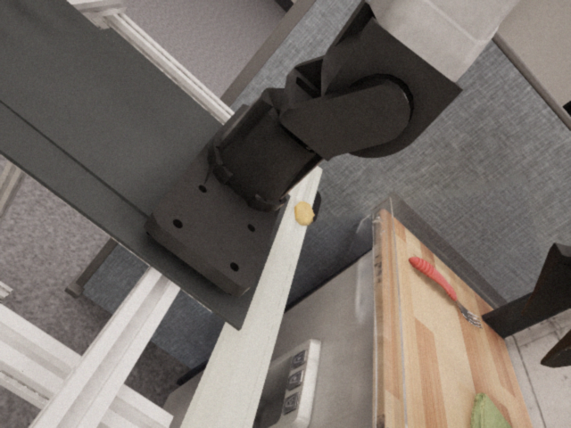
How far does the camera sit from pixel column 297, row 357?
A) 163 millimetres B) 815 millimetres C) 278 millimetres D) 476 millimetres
D)
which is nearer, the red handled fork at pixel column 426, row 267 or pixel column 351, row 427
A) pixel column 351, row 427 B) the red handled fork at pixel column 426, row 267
A)
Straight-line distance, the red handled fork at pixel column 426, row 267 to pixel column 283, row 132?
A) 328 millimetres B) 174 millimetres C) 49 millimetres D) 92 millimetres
A)
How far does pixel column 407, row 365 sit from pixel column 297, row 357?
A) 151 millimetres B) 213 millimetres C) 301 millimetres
A)
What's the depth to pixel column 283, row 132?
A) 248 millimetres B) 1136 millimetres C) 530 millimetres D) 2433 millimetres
A)
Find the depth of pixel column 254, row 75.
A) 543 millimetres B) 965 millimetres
A)
